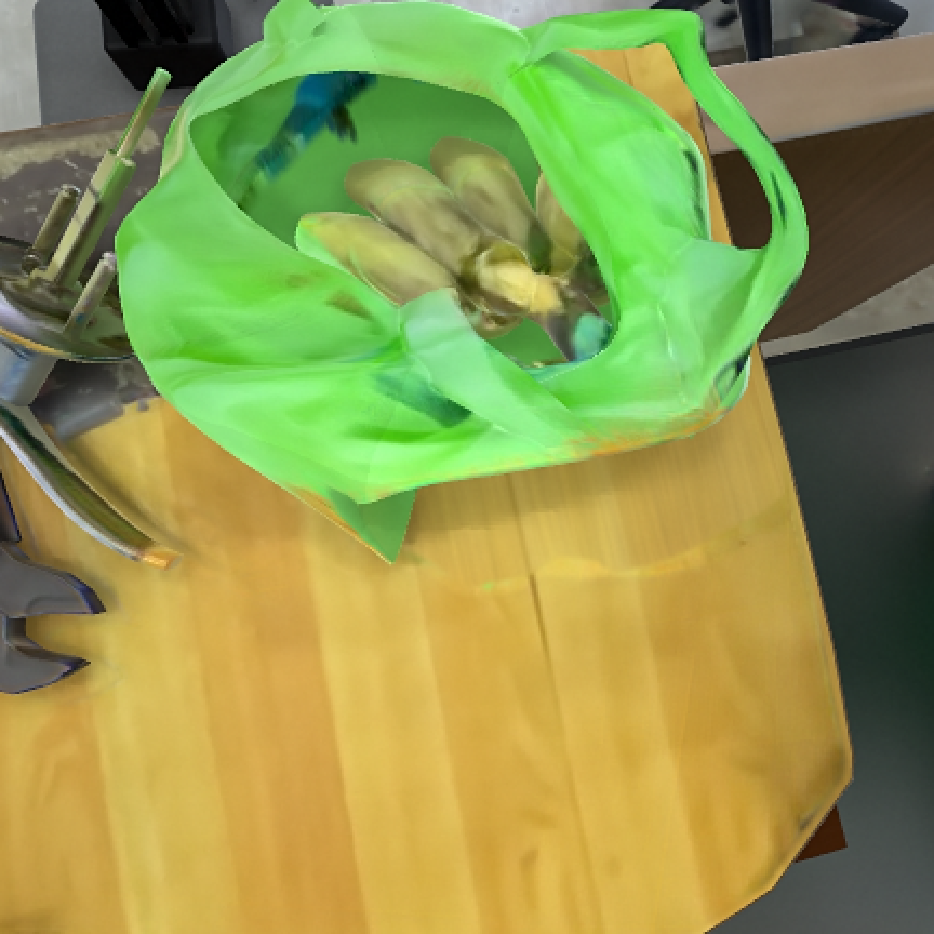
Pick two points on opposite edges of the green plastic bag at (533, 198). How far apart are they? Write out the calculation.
True size ≈ 23.3 cm
Opposite edges: (142, 364), (745, 109)
Apparent size = sqrt((745 - 142)^2 + (364 - 109)^2) = 655 px
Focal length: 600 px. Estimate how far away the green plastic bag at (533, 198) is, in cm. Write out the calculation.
Distance from the camera = focal length * true size / apparent size = 600 * 23.3 / 655 = 21.3 cm
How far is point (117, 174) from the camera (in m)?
0.216
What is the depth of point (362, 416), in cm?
20.4
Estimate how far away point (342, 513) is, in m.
0.214
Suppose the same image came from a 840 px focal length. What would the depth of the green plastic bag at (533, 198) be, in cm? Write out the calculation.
Distance from the camera = focal length * true size / apparent size = 840 * 23.3 / 655 = 29.9 cm
